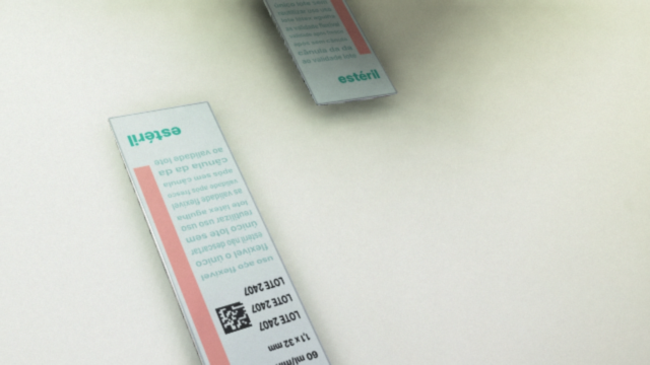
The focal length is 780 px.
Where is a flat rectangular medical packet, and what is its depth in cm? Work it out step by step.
Position in the image: (202, 179)
Opposite edges: (163, 267), (264, 220)
Span in the image = sqrt((264 - 163)^2 + (267 - 220)^2) = 111 px
Real span: about 3.7 cm
Distance from the camera = focal length * real span / span in the image = 780 * 3.7 / 111 = 26.0 cm
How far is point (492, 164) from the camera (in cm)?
31.5
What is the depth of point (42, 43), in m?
0.286
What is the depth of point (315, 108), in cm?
30.5
